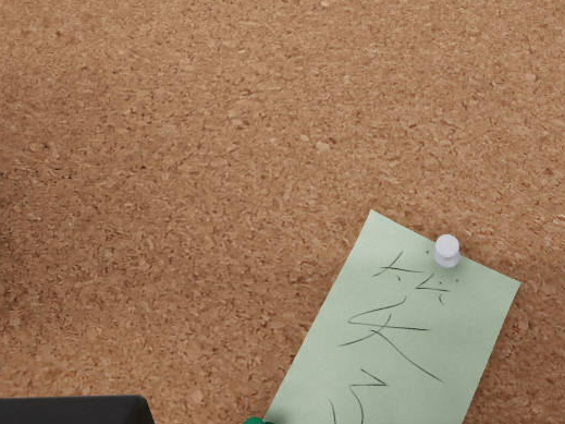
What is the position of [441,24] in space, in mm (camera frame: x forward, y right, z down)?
(201, 59, -70)

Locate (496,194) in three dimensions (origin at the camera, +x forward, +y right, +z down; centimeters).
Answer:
(17.8, 7.1, -0.6)

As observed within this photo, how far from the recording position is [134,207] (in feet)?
0.646

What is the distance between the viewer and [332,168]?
190 millimetres

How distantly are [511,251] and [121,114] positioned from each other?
5.55 inches

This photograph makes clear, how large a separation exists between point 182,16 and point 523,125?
13.2 cm

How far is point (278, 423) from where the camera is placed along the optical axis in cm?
16.8

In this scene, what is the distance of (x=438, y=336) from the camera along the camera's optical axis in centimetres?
16.7

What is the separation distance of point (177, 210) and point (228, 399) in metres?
0.062

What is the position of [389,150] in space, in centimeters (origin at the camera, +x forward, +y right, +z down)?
(18.9, 3.7, -2.1)

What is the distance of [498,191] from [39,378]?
0.499ft

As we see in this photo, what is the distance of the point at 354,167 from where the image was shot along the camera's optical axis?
189mm

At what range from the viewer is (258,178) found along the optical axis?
193 mm

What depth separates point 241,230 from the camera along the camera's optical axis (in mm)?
189

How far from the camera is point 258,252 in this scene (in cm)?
18.6

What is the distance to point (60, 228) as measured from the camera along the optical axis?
199mm
